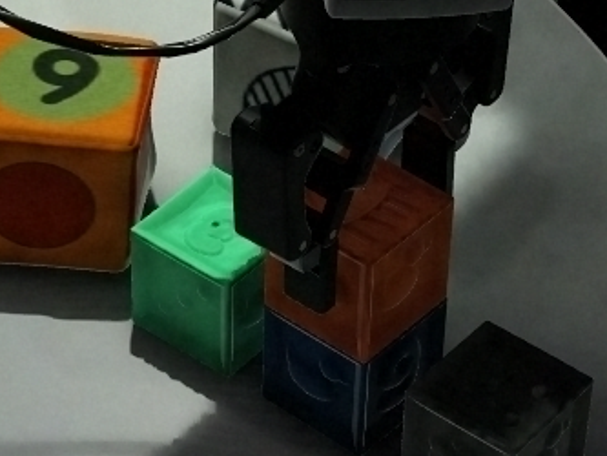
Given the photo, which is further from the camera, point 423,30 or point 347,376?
point 347,376

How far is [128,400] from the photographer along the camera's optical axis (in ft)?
3.948

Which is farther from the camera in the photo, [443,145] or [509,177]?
[509,177]

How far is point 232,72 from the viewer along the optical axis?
4.266 feet

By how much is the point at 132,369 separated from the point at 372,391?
0.111 meters

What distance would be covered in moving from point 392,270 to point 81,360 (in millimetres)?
159

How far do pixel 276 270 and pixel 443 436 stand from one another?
95 mm

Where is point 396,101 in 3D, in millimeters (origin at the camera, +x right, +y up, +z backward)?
(34, 47, -1068)

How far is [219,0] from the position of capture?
1282 mm

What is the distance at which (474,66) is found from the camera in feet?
3.763

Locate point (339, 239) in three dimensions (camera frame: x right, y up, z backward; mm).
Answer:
(14, -5, -1122)

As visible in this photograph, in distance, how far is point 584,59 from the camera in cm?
138.8

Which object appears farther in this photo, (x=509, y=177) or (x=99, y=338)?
(x=509, y=177)

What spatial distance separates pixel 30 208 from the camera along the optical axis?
1.234 metres

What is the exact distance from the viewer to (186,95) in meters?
1.357

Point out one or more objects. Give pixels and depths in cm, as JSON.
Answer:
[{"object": "blue cube", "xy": [372, 400], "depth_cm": 117.3}, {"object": "grey cube", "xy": [516, 407], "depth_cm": 113.4}]

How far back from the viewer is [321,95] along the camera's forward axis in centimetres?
104.6

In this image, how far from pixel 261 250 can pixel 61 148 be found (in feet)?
0.309
